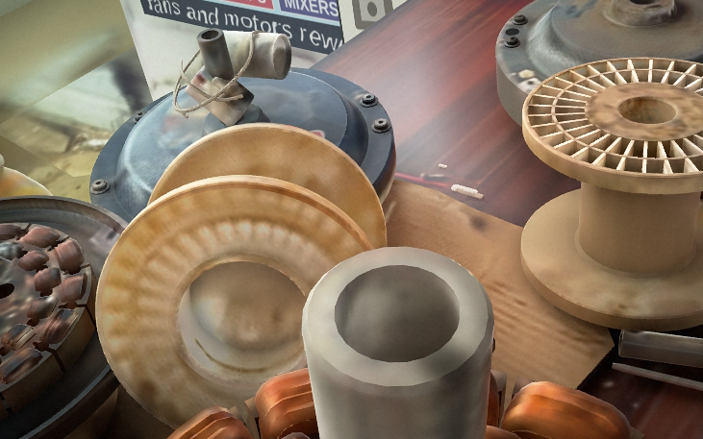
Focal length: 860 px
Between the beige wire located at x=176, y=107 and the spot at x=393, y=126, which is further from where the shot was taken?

The farther one is the spot at x=393, y=126.

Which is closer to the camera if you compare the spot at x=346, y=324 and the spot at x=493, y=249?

The spot at x=346, y=324 is the nearer one.

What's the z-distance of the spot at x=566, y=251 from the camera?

It's roughly 0.47m from the lens.

